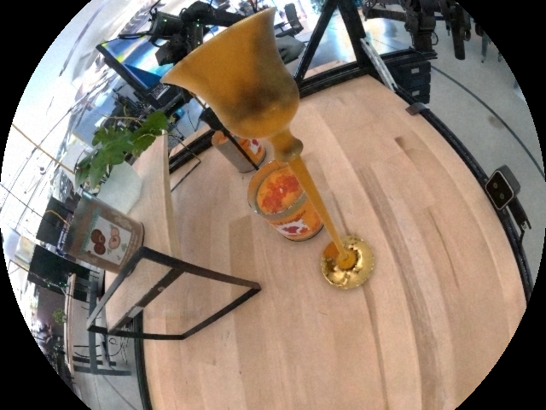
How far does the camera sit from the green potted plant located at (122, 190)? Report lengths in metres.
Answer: 0.218 metres
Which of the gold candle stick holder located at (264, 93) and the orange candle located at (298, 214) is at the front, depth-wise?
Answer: the gold candle stick holder
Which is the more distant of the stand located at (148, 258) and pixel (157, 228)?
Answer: pixel (157, 228)
